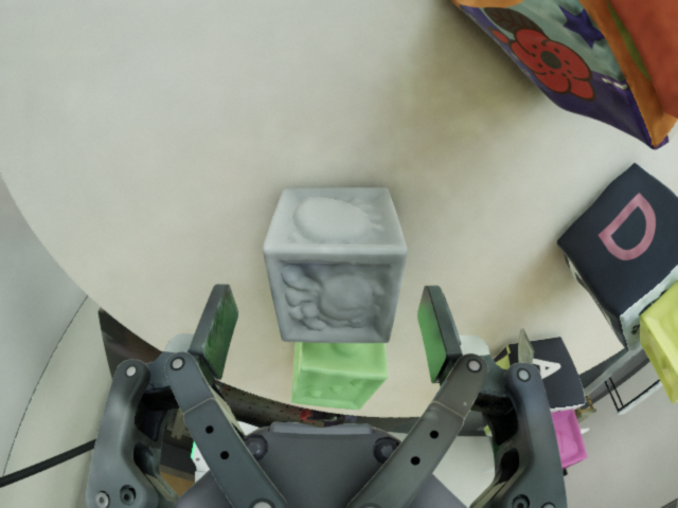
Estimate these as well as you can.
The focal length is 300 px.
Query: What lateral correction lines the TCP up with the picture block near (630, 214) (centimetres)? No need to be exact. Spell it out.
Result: right: eighteen centimetres
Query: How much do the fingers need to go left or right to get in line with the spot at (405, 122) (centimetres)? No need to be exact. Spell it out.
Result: right: four centimetres
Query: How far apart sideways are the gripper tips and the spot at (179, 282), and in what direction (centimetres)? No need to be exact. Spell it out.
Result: left: eleven centimetres
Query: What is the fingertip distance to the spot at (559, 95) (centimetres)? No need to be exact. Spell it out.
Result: fourteen centimetres
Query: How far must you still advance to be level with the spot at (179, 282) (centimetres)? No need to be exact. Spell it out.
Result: four centimetres
